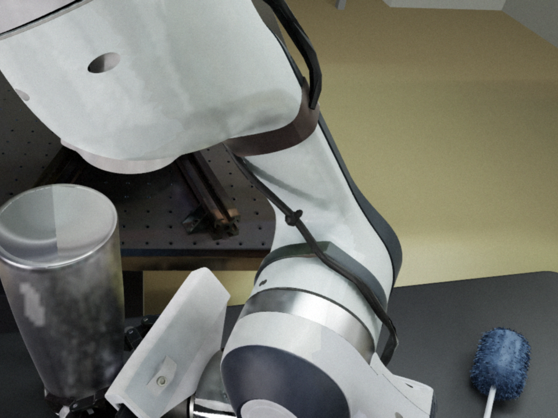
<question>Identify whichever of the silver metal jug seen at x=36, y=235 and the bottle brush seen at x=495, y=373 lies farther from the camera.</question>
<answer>The bottle brush.</answer>
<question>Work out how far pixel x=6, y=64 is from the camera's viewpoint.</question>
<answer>I'd estimate 19.8 cm.</answer>
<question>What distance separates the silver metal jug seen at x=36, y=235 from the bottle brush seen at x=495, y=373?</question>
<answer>Somewhere around 50.6 cm.</answer>
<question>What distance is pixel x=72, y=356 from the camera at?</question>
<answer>About 43.7 cm.</answer>
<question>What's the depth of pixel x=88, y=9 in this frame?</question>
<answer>It's about 17.7 cm away.</answer>
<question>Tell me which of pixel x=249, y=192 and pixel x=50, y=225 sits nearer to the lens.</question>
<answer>Pixel x=50, y=225 is nearer the lens.</answer>
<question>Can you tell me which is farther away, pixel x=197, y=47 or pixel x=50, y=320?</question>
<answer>Pixel x=50, y=320.</answer>
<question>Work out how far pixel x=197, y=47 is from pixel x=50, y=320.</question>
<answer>Somewhere around 28.7 cm.</answer>
